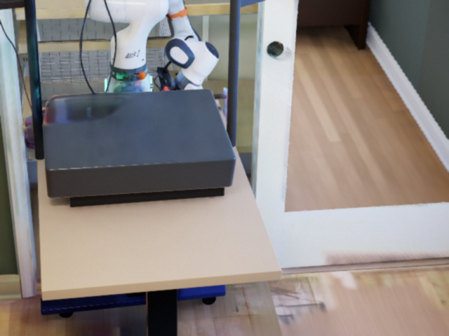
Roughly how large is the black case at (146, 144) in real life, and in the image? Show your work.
Real size ~ 51.7 cm
Edge pixels: (44, 152), (229, 139)
Size in pixels = sqrt((229 - 44)**2 + (152 - 139)**2) = 185 px
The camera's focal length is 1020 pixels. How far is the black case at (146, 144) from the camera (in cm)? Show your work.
Distance from the camera = focal length * real size / size in pixels = 1020 * 51.7 / 185 = 285.0 cm
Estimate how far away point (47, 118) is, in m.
2.940
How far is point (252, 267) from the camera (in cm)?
263.2
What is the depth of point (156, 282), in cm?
257.3
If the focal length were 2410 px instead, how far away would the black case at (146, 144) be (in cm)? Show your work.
Distance from the camera = focal length * real size / size in pixels = 2410 * 51.7 / 185 = 673.5 cm
